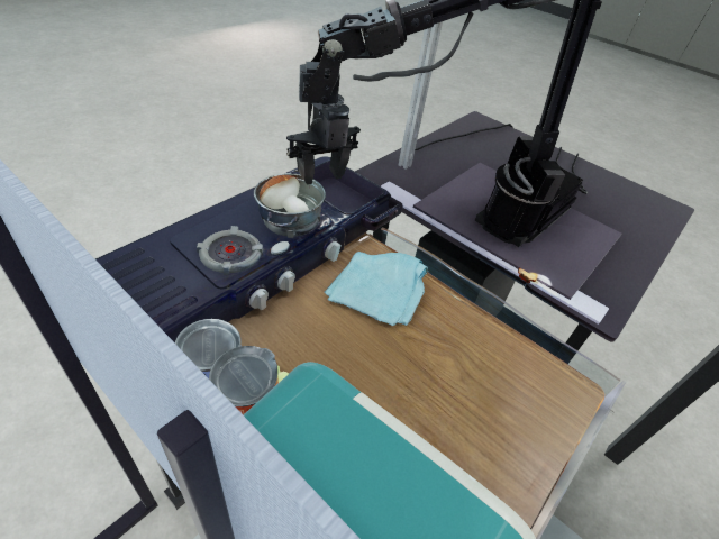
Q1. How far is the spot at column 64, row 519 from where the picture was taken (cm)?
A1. 99.9 cm

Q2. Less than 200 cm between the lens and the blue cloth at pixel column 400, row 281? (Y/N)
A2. Y

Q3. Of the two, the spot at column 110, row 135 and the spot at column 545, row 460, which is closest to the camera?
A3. the spot at column 545, row 460

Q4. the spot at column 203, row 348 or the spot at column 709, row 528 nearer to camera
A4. the spot at column 203, row 348

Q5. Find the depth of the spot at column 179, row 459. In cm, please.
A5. 25.9 cm

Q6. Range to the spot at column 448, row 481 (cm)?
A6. 31.0 cm

